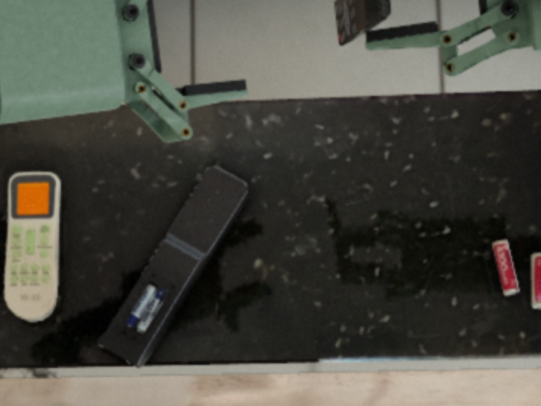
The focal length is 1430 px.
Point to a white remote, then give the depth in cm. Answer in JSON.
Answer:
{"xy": [32, 201], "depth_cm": 135.7}

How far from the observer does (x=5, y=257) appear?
4.406 ft

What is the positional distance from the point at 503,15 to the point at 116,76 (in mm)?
269

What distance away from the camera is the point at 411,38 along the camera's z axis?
1.016m

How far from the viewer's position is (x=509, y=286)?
1.339 meters

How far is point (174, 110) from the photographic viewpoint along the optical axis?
102.0 centimetres

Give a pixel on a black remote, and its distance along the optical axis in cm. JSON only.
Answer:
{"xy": [164, 271], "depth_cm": 134.2}

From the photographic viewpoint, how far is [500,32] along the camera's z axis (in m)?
1.004

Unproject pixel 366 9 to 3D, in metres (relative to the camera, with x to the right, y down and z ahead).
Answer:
(0.066, -0.132, 0.992)

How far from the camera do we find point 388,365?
4.477 ft

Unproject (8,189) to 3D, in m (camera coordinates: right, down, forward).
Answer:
(-0.252, -0.014, 1.362)

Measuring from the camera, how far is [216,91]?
1038 mm

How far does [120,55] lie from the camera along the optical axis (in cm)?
99.3
